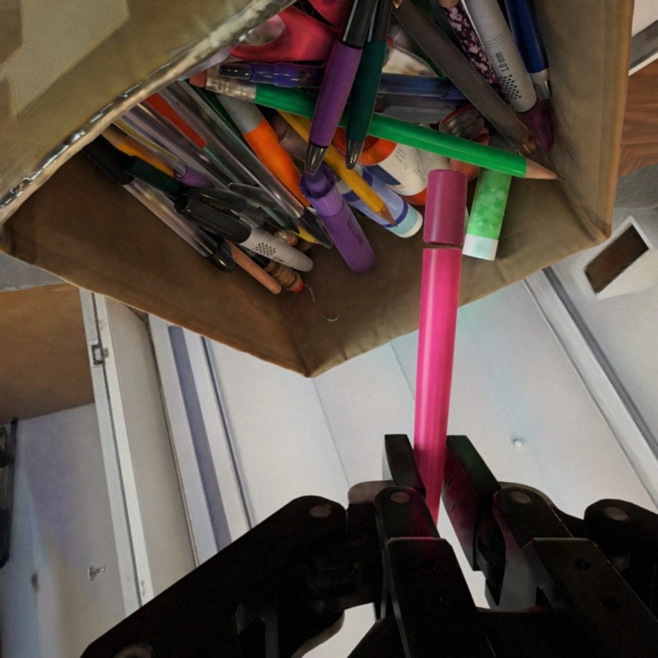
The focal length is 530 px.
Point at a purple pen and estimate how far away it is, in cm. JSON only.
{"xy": [332, 88], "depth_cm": 19.9}
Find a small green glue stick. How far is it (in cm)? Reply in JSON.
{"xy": [498, 187], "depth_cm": 30.7}
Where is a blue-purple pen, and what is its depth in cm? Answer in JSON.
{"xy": [289, 80], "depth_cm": 19.9}
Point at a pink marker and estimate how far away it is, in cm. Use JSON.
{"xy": [440, 377], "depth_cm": 14.8}
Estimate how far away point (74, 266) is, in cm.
19.1
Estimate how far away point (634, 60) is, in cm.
30.9
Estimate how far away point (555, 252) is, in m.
0.306
